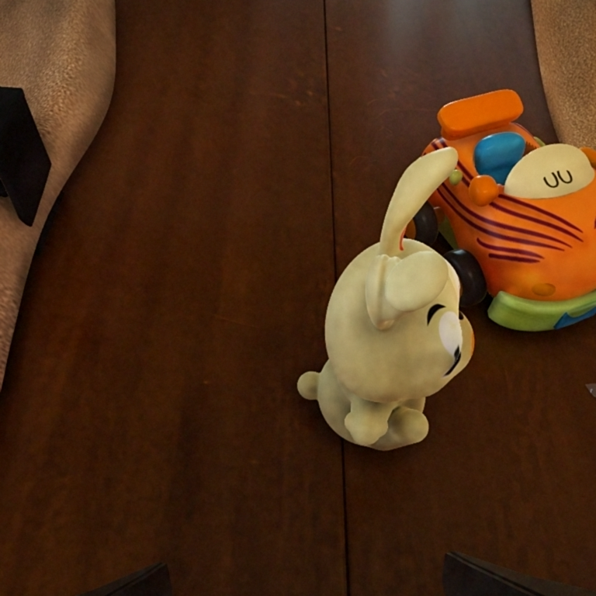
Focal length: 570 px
Ranking the cream bunny figurine near (394, 290) and the point at (348, 583) by distance from the camera, which comes out farther?
a. the cream bunny figurine near (394, 290)
b. the point at (348, 583)
b
Depth ordering question: the point at (206, 403) in front of the point at (153, 226) relative to the camera?
a. Yes
b. No
a
I want to know how far the point at (37, 190) is from the camera.
a. 0.308 metres
b. 0.541 metres
a
Quick one: depth of the point at (294, 516)?
a. 0.127 metres
b. 0.228 metres
b
